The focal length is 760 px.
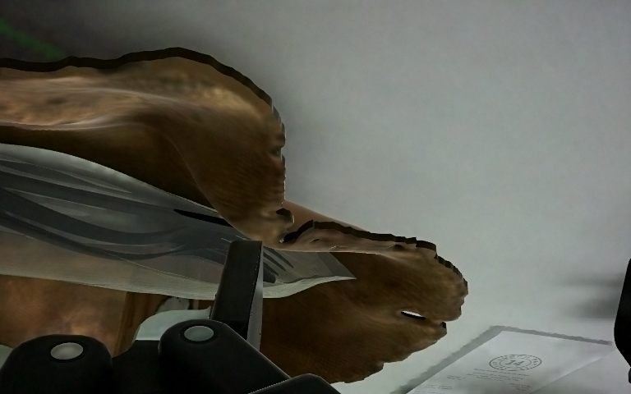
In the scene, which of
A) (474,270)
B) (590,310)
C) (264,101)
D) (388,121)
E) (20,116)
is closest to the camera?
(264,101)

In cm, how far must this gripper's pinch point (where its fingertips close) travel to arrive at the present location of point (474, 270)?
22.0

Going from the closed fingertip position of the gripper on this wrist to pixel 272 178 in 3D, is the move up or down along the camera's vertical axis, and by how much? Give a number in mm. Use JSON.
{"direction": "up", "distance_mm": 21}

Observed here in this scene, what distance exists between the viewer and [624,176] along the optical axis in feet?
0.991

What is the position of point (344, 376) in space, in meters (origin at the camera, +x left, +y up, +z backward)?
(-0.015, -0.093, -0.390)

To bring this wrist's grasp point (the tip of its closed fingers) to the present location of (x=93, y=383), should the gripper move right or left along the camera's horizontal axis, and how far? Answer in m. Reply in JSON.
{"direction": "left", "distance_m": 0.057}

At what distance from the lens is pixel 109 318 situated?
39.2 cm

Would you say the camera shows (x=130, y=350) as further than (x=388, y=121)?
No

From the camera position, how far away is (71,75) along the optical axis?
0.173 metres

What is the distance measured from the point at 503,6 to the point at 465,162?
0.085 m

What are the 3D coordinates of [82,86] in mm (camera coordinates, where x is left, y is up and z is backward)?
(56, 27, -183)

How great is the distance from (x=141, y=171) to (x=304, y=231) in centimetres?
8.2

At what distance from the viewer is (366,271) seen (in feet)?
1.007

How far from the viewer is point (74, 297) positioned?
1.223 feet

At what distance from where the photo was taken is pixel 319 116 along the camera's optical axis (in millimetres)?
274

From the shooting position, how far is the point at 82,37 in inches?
9.49

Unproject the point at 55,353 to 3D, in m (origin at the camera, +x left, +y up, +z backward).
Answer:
(0.036, -0.022, -0.106)

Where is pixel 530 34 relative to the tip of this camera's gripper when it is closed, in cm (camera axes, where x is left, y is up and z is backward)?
(-3.9, 6.6, -6.3)

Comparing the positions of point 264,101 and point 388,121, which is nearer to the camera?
point 264,101

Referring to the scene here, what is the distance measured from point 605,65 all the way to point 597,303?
0.206 meters

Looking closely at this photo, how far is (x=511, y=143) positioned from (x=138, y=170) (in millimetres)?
143

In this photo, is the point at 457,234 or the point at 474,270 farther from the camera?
the point at 474,270

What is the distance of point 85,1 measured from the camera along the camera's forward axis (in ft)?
0.746

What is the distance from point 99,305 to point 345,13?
0.732ft

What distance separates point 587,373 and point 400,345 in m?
0.233

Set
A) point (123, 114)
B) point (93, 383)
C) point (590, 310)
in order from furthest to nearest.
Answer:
point (590, 310)
point (123, 114)
point (93, 383)

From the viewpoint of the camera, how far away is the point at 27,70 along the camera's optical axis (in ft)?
0.561
